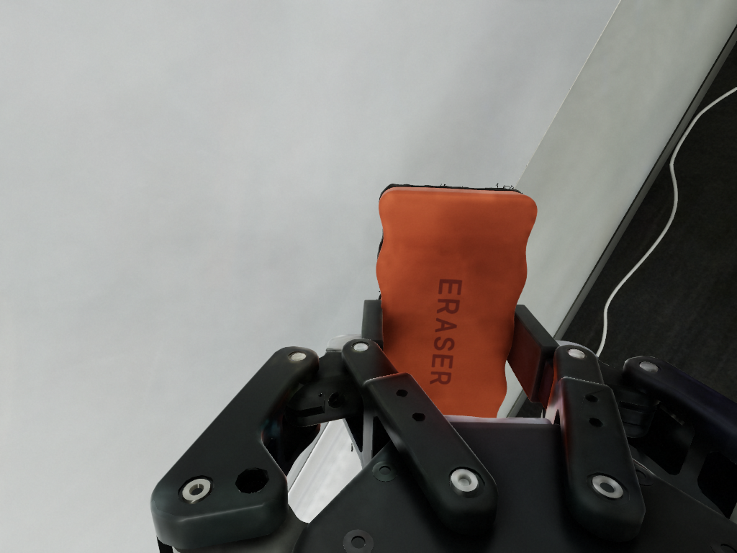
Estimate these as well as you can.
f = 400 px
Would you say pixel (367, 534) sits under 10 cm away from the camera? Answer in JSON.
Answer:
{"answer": true}
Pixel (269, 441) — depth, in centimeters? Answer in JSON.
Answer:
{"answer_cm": 9.5}
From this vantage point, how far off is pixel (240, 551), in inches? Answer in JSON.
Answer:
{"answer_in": 2.9}
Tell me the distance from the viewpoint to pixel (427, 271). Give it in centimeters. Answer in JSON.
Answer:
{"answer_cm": 15.1}
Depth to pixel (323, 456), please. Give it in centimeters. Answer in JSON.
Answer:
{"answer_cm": 31.5}
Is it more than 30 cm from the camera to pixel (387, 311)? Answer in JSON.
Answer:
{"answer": false}
